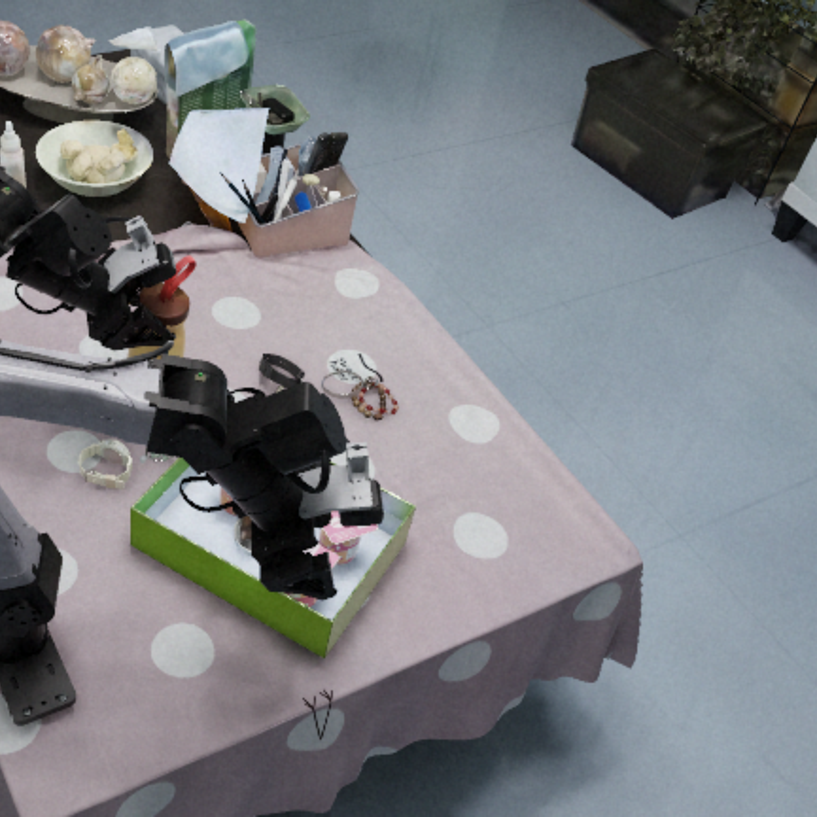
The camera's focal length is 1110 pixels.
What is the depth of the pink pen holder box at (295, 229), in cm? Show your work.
Actual size ~ 19.2 cm
Opposite edges: (253, 255), (359, 192)
Size in the image = sqrt((359 - 253)**2 + (255 - 192)**2) = 123 px
Depth = focal length * actual size / size in the image = 1110 * 19.2 / 123 = 173.3 cm
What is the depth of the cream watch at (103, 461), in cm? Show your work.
Actual size ~ 7.1 cm
Opposite edges: (79, 455), (132, 469)
Size in the image = sqrt((132 - 79)**2 + (469 - 455)**2) = 55 px
Depth = focal length * actual size / size in the image = 1110 * 7.1 / 55 = 143.3 cm
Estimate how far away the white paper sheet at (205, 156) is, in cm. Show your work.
Actual size ~ 13.8 cm
Opposite edges: (172, 151), (258, 166)
Size in the image = sqrt((258 - 172)**2 + (166 - 151)**2) = 87 px
Depth = focal length * actual size / size in the image = 1110 * 13.8 / 87 = 176.1 cm
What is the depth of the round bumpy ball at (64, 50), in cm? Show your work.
Actual size ~ 9.2 cm
Opposite edges: (51, 78), (75, 29)
Size in the image = sqrt((75 - 51)**2 + (78 - 29)**2) = 55 px
Depth = focal length * actual size / size in the image = 1110 * 9.2 / 55 = 185.7 cm
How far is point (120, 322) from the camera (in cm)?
128.3
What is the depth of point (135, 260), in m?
1.266
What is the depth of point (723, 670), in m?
1.838
